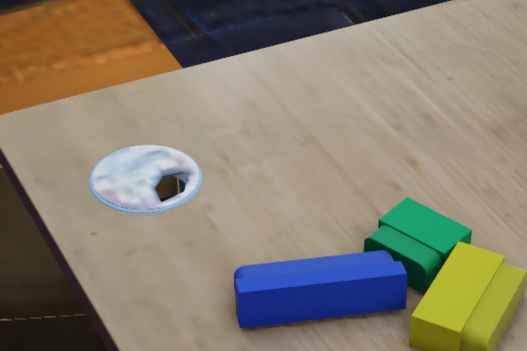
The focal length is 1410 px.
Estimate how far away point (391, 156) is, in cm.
122.5
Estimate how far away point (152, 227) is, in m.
1.136
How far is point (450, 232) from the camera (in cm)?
109.3
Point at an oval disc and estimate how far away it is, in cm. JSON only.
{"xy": [122, 178], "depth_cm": 118.2}
